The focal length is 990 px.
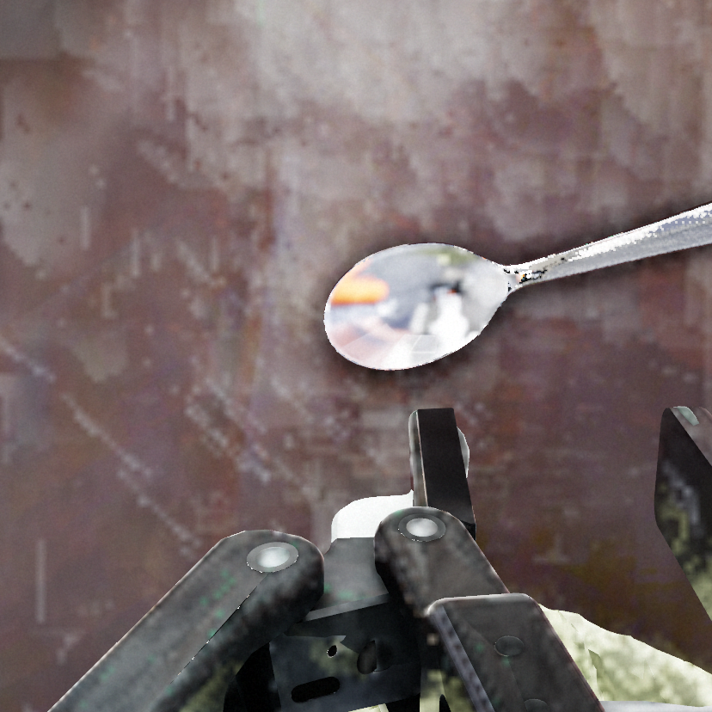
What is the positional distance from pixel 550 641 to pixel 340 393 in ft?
0.544

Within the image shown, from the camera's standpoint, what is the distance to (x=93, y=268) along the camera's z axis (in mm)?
254

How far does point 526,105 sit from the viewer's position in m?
0.251

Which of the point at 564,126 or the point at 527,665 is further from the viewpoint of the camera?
the point at 564,126

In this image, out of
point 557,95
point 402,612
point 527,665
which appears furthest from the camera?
point 557,95

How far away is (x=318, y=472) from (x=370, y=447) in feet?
0.049

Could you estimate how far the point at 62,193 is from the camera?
0.253m

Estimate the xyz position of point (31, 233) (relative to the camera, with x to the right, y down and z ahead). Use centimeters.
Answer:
(-8.3, -3.1, 25.4)

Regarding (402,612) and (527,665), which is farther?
(402,612)

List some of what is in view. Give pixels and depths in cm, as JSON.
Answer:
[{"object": "spoon", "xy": [440, 316], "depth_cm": 25.3}]

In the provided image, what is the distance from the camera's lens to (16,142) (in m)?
0.252

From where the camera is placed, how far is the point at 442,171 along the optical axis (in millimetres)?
252

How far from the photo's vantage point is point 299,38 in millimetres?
250

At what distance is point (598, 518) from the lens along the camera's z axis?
260mm

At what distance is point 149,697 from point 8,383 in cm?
18.0

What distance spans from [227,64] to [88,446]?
105mm

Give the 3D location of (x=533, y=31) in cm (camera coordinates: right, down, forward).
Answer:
(4.5, -8.2, 24.9)

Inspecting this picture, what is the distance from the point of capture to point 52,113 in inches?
9.89
